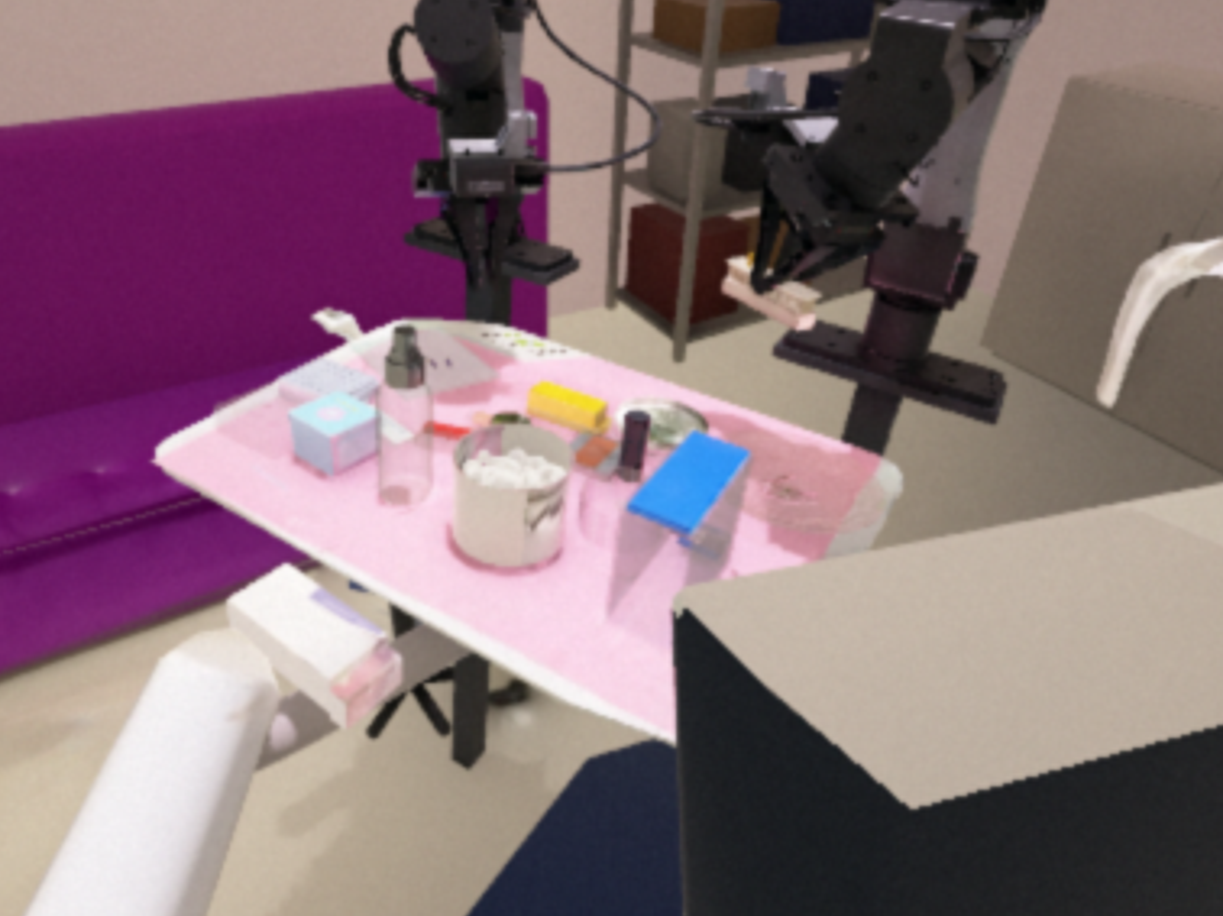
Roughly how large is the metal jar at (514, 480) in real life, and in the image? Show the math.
Physical size ≈ 9.4 cm
Opposite edges: (514, 424), (514, 566)
Apparent size = 566 - 424 = 142 px
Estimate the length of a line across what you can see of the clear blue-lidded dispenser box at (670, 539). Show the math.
Physical size ≈ 12.6 cm
Opposite edges: (647, 644), (696, 431)
Apparent size = sqrt((696 - 647)^2 + (644 - 431)^2) = 219 px
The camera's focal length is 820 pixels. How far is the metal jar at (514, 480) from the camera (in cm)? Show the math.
Distance from the camera = focal length * physical size / apparent size = 820 * 9.4 / 142 = 54.3 cm
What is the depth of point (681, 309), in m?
2.520
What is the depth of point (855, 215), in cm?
52.0
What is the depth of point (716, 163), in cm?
244.3
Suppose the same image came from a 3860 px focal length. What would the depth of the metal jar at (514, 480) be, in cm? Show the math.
Distance from the camera = focal length * physical size / apparent size = 3860 * 9.4 / 142 = 255.5 cm
